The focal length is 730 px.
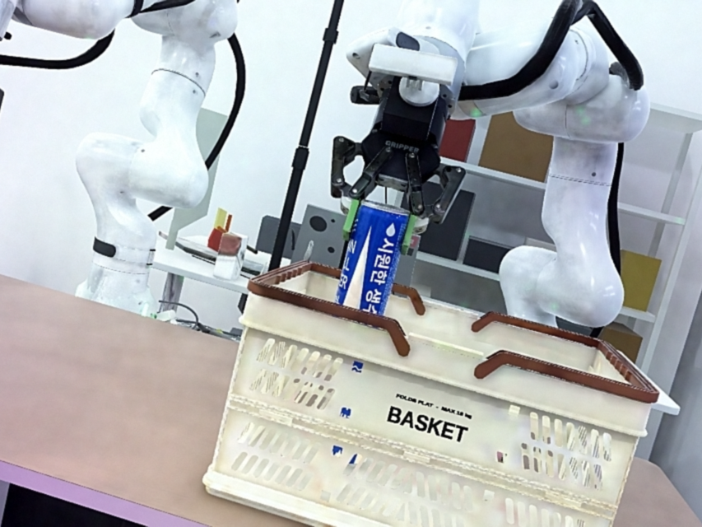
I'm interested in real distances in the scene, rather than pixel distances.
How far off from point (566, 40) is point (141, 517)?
0.64 metres

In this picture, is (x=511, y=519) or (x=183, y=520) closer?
(x=183, y=520)

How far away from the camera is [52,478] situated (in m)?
0.66

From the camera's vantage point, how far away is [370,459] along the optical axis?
859 millimetres

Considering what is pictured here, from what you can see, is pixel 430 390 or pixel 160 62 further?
pixel 160 62

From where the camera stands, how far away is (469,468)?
0.65m

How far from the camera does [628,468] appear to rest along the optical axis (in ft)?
2.07

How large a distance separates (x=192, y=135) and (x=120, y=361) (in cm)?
57.0

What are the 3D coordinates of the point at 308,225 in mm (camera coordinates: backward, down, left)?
(-2122, -112, 125)

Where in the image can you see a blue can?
(378, 250)

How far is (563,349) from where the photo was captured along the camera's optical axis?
2.831 ft

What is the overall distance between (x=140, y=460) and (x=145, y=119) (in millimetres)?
859

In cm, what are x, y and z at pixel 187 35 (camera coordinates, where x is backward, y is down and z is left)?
(-141.2, -44.0, 31.6)

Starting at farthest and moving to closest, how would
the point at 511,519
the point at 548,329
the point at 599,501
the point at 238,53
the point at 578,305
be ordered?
the point at 238,53, the point at 578,305, the point at 548,329, the point at 511,519, the point at 599,501

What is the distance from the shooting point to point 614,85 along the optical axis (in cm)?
112.0

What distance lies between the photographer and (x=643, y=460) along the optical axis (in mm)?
1154

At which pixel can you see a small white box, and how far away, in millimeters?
[227, 263], 1847 millimeters

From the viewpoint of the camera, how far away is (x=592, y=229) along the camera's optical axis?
1241 millimetres

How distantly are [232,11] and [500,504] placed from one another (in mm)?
1076

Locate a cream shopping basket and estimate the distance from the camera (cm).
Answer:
(429, 449), 66.0 cm
